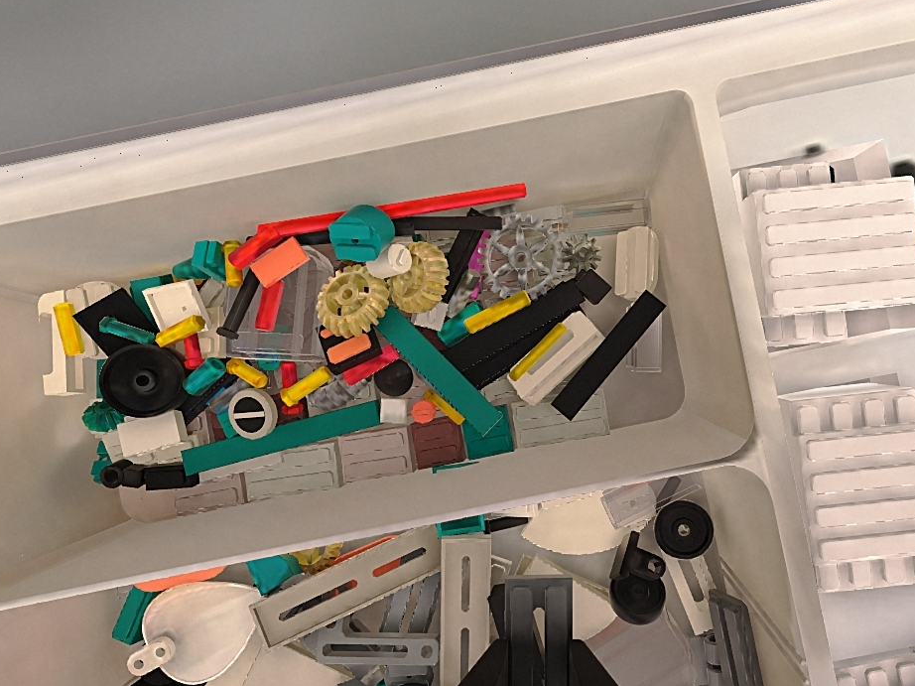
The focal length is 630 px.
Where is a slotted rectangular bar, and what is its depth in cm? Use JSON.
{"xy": [479, 627], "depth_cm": 20.5}
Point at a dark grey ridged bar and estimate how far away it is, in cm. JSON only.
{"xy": [733, 618], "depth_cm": 19.3}
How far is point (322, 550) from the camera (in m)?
0.222
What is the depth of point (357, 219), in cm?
17.5
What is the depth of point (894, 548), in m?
0.151
